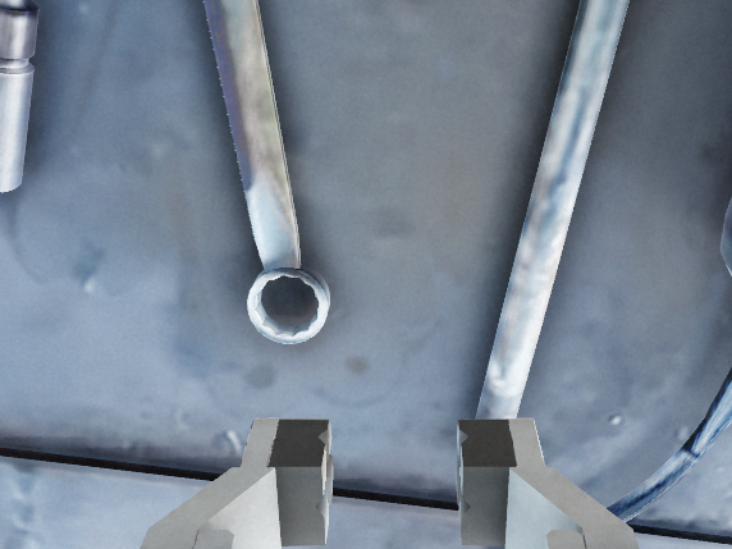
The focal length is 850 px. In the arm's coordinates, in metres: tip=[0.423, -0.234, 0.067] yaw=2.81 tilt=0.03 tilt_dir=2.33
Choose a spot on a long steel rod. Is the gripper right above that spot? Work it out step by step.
Long steel rod: at (609, 8)
Where the gripper would land: (390, 252)
Offset right in the picture: about 0.054 m
Offset up in the picture: about 0.073 m
Picture right, in the arm's axes = (cos(yaw), sin(yaw)) = (cos(2.81), sin(2.81)) = (-0.946, 0.326)
Picture up, in the arm's axes = (-sin(yaw), cos(yaw)) = (-0.326, -0.946)
Move = offset right * picture right + offset up * picture up = 0.054 * (-0.946, 0.326) + 0.073 * (-0.326, -0.946) = (-0.075, -0.051) m
New position = tip + move = (0.423, -0.234) + (-0.075, -0.051) = (0.348, -0.285) m
Distance to move = sqrt((-0.075)^2 + (-0.051)^2) = 0.091 m
Lined up (within 0.02 m)? 0.091 >= 0.02, so no
